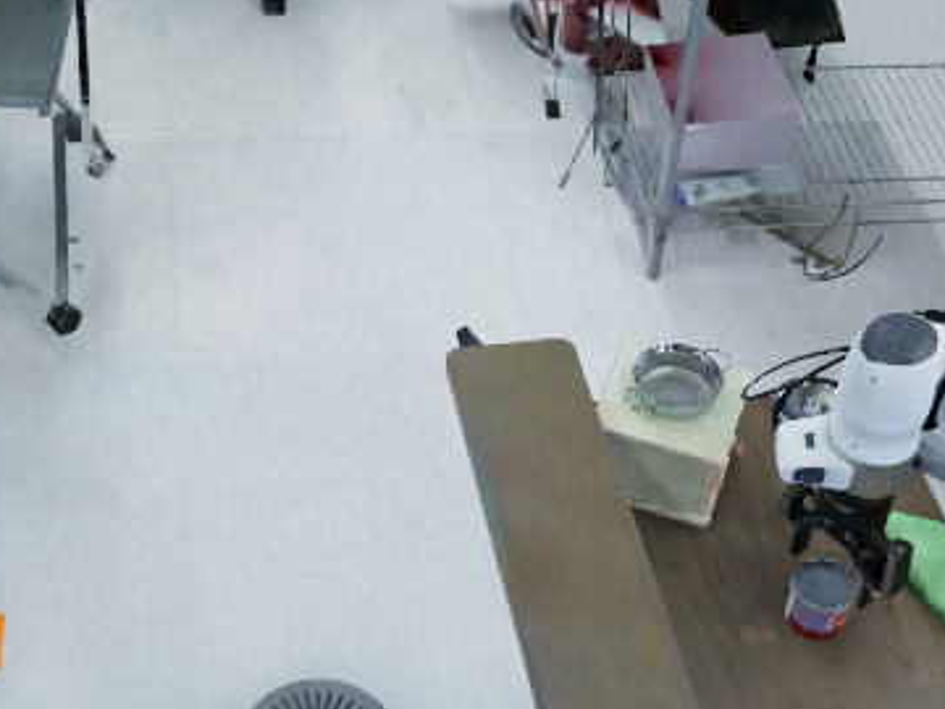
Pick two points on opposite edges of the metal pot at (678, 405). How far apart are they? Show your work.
Real span ≈ 10.0 cm
Edge pixels: (633, 365), (719, 394)
Apparent span = √((719 - 633)² + (394 - 365)²) = 91 px
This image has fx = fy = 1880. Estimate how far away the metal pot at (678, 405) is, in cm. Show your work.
Distance from the camera = focal length · real span / apparent span = 1880 · 10.0 / 91 = 206.6 cm
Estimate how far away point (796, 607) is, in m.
1.962
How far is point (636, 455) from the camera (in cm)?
204.6
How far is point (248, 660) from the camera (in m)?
2.771
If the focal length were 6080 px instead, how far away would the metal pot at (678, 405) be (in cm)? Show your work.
Distance from the camera = focal length · real span / apparent span = 6080 · 10.0 / 91 = 668.1 cm
